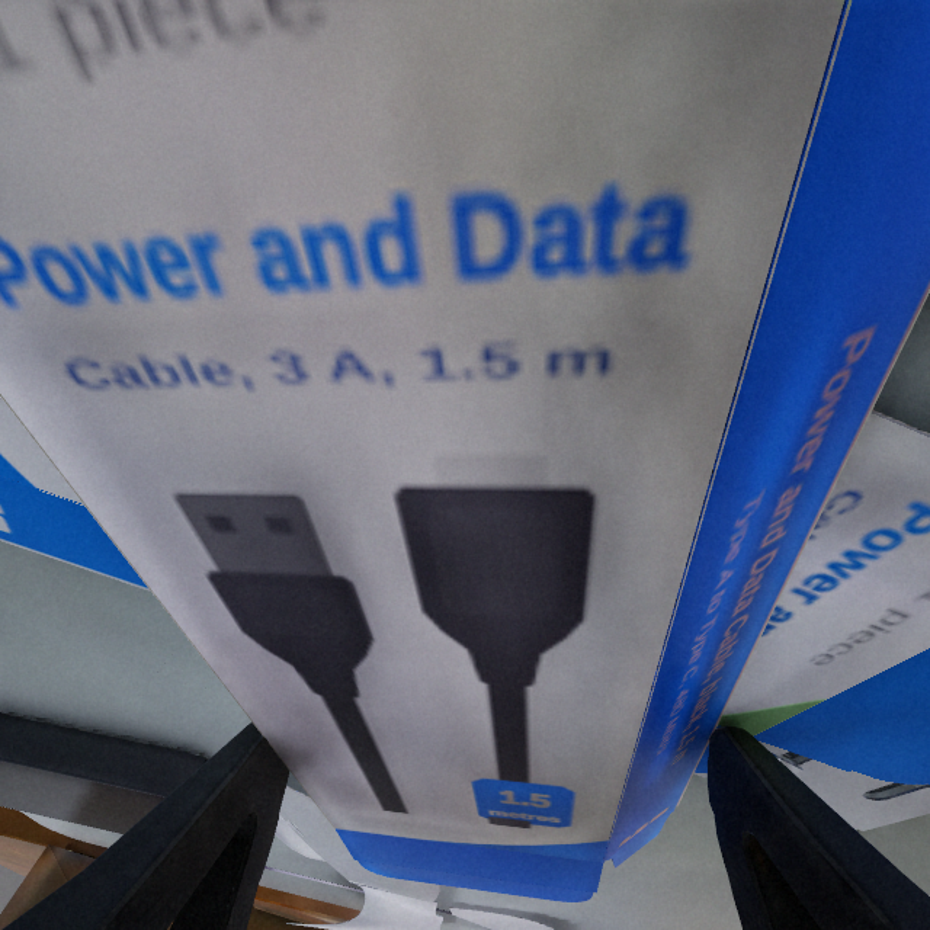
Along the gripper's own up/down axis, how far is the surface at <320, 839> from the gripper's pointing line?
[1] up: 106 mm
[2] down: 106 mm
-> 2
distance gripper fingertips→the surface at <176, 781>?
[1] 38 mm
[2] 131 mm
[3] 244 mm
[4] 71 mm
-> 2
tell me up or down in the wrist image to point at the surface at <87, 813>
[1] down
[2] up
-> 1
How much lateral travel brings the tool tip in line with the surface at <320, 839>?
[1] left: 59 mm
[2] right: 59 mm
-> 1
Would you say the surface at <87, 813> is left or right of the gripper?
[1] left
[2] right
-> 1
